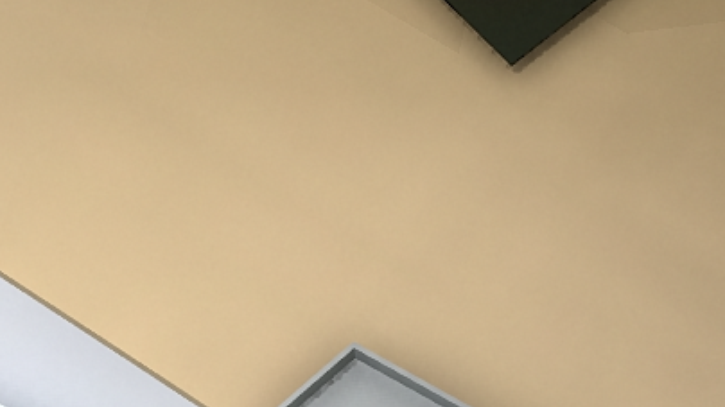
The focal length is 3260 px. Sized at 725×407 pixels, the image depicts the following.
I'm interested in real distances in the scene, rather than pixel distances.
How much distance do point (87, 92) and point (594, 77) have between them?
0.140 metres

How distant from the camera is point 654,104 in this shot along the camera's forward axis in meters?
0.894

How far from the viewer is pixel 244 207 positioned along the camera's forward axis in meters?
0.885

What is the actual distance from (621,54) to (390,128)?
0.221 ft

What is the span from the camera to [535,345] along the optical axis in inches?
33.99

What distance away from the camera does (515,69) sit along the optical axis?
90.0 cm

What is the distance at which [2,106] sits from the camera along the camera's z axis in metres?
0.902

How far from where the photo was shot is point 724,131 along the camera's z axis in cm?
88.9

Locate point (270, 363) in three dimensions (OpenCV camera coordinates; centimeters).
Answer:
(-2.4, 4.2, 86.4)

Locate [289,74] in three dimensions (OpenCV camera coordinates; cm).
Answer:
(-2.0, -3.6, 90.3)

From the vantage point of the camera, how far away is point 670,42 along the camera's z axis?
0.902 meters

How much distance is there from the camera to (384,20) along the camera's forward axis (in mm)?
909

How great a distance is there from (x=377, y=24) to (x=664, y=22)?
0.261ft

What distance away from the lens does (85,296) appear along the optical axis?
34.45 inches

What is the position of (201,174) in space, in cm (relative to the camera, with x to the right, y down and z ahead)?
(-4.4, -0.8, 89.0)

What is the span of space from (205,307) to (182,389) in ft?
0.080

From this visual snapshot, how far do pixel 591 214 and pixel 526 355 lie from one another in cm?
4.5

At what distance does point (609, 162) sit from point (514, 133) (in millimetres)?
27
